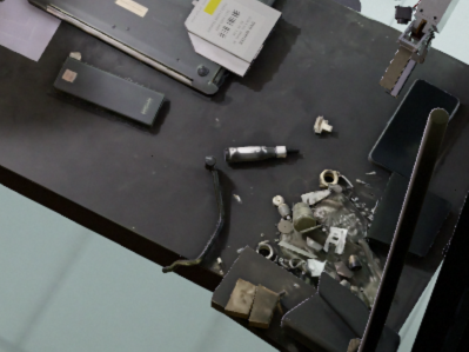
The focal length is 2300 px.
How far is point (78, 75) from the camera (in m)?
3.604
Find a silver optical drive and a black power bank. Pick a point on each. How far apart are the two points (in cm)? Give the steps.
Silver optical drive: pixel (222, 40), depth ≈ 361.3 cm
Black power bank: pixel (120, 99), depth ≈ 358.5 cm
Offset across the image ≈ 18.5 cm
Depth offset = 361.3 − 358.5 = 2.8 cm
Straight-line distance = √(offset across the image² + depth offset²) = √(18.5² + 2.8²) = 18.7 cm
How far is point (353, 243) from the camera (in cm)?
348.4
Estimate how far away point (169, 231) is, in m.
3.503
